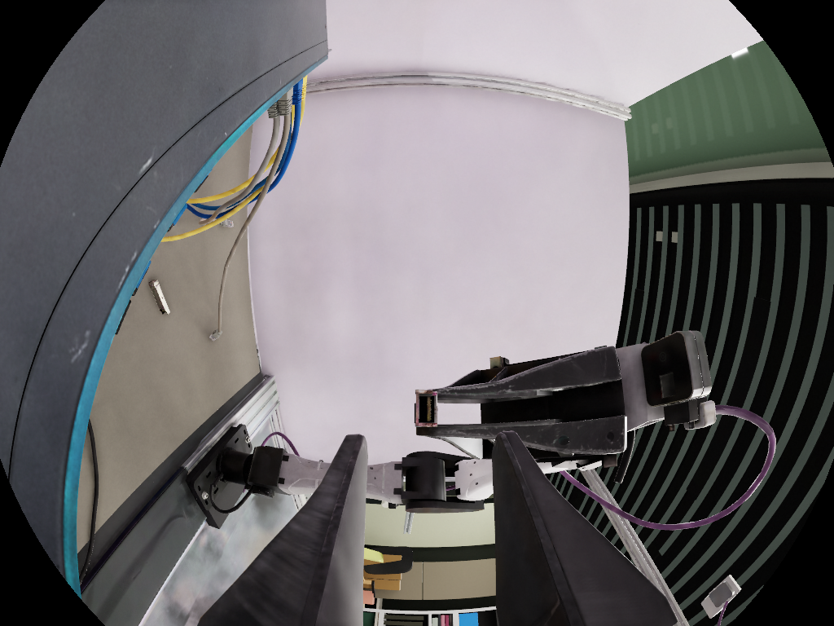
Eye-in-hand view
What is the forward (approach-axis) distance from the jaw tips to the blue cables at (x=279, y=175)? I need it in centimetres. 21.6 centimetres
remaining fingertip advance to the yellow cables at (x=234, y=210)? I need it in centimetres. 23.1 centimetres
How far is the fingertip position from point (x=560, y=440)? I need it in centimetres. 8.9 centimetres
The blue cables at (x=279, y=175) sideways from the fingers: how far? I need it in centimetres. 14.4 centimetres left
Distance the end effector must still advance to draw even with the silver transceiver module at (x=423, y=411)? I need it in centimetres. 1.9 centimetres
20 centimetres forward along the gripper axis — would that still leave it short of the grey cables at (x=286, y=125)? Yes or no? no
How far does the grey cable at (x=205, y=221) sit from the gripper fingertips? I need it in centimetres. 38.7 centimetres
What advance is still needed to bring the fingertips level with point (x=148, y=352)? I need it in centimetres. 20.4 centimetres
